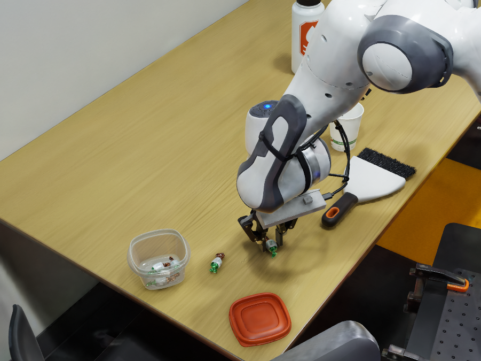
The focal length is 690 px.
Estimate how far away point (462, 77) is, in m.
0.879
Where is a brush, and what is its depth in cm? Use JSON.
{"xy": [371, 180], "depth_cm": 160.9}
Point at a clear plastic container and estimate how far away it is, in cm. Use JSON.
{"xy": [141, 259], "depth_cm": 143.2}
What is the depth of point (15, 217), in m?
1.556
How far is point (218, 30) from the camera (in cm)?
220.1
